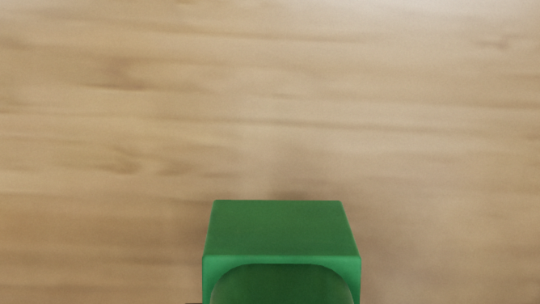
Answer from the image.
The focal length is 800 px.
Along the camera's viewing axis, the surface at (523, 243) is 229 millimeters out.
Along the camera's viewing axis, the surface at (36, 100) is 218 millimeters out.
Along the camera's viewing axis, the surface at (474, 29) is 216 millimeters out.
Along the camera's viewing axis, the surface at (536, 78) is 219 millimeters out.
Along the camera's viewing axis, the surface at (95, 82) is 217 millimeters out.
